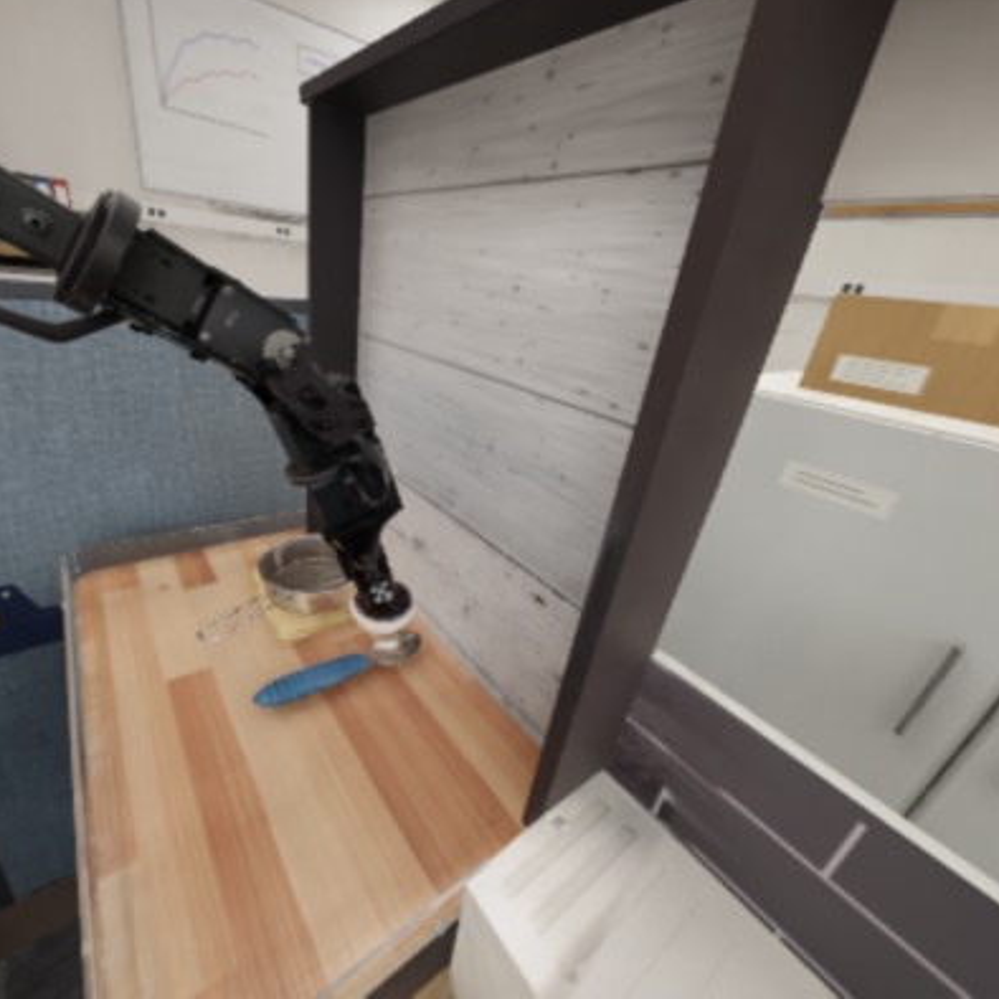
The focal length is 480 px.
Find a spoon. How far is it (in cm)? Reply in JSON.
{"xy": [320, 678], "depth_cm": 35.2}
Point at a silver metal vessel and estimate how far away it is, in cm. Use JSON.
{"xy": [308, 571], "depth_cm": 47.8}
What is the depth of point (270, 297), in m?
0.47
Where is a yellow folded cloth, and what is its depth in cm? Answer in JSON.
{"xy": [295, 630], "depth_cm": 40.2}
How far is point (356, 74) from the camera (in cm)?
30.1
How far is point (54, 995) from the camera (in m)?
0.57
